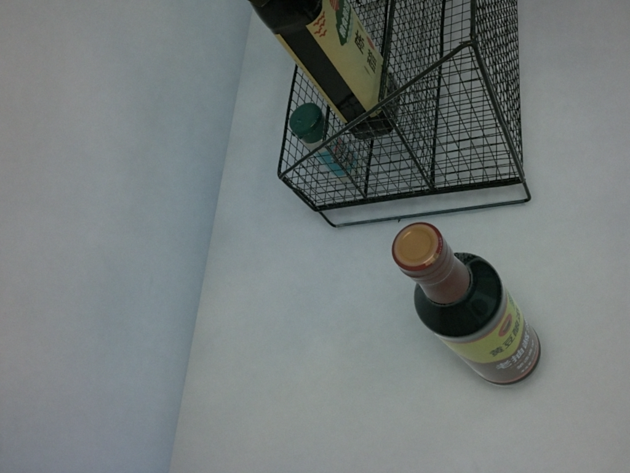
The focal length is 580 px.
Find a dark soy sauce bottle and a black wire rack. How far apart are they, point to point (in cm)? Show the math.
Dark soy sauce bottle: at (486, 331), depth ≈ 39.0 cm
Black wire rack: at (466, 209), depth ≈ 60.6 cm
Gap across the image ≈ 10.2 cm
Depth gap = 60.6 − 39.0 = 21.6 cm
Distance = √(gap across the image² + depth gap²) = √(10.2² + 21.6²) = 23.9 cm
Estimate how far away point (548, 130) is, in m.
0.604
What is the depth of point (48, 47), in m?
0.589
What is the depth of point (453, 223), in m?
0.611
